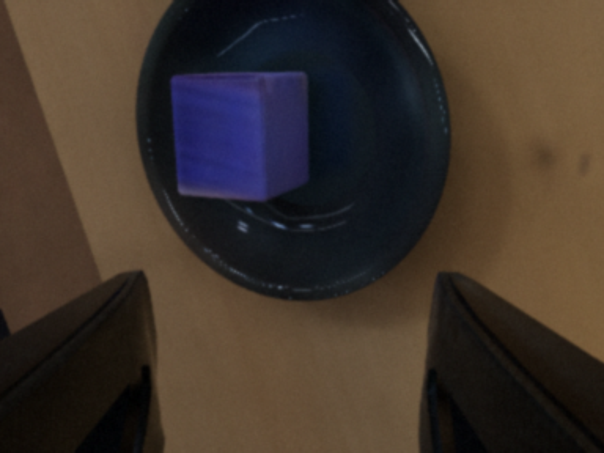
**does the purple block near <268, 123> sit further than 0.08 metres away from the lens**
yes

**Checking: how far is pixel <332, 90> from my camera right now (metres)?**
I'd estimate 0.174 metres.

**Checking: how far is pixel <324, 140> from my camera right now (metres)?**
0.178 metres from the camera.

